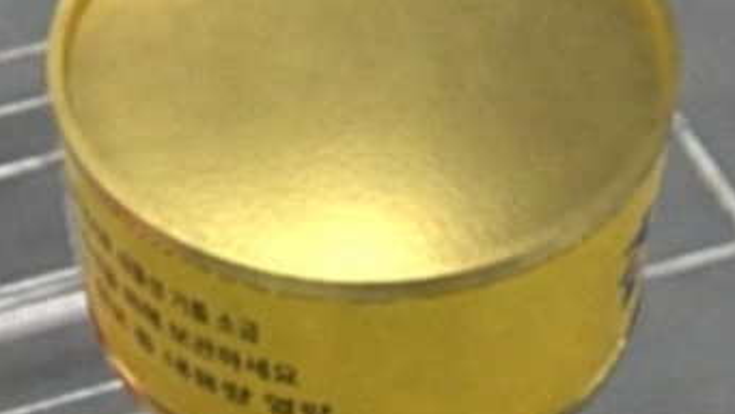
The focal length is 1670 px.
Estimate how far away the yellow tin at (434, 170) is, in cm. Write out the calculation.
Physical span ≈ 6.5 cm
Endpoints: (67, 170), (661, 170)
Span in pixels = 661 − 67 = 594 px
Depth = focal length × physical span / span in pixels = 1670 × 6.5 / 594 = 18.3 cm
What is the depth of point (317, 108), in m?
0.192
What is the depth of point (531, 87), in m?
0.194
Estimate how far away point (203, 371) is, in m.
0.191
